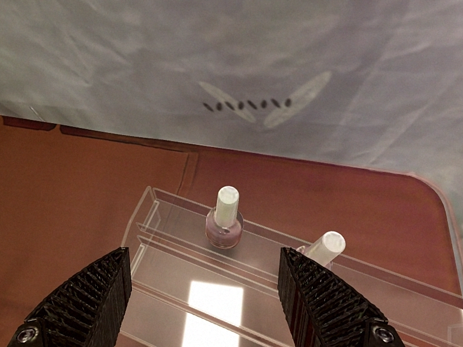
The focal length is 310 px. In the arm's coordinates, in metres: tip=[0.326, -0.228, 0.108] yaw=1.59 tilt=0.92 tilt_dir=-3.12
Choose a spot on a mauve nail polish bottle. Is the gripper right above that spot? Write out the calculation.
Mauve nail polish bottle: pixel (220, 242)
Going straight down, the gripper lands at: (206, 300)
Offset right in the image: about 0.013 m
Offset up in the image: about 0.042 m
Image right, in the arm's axes = (cos(yaw), sin(yaw)) = (cos(1.59), sin(1.59)) = (-0.019, 1.000)
Image up, in the arm's axes = (-sin(yaw), cos(yaw)) = (-1.000, -0.019)
Move = offset right * image right + offset up * image up = 0.013 * (-0.019, 1.000) + 0.042 * (-1.000, -0.019) = (-0.042, 0.012) m
Goal = tip + move = (0.326, -0.228) + (-0.042, 0.012) = (0.284, -0.216) m
Length of the move = sqrt((-0.042)^2 + 0.012^2) = 0.044 m
Lined up (within 0.02 m)? 0.044 >= 0.02, so no
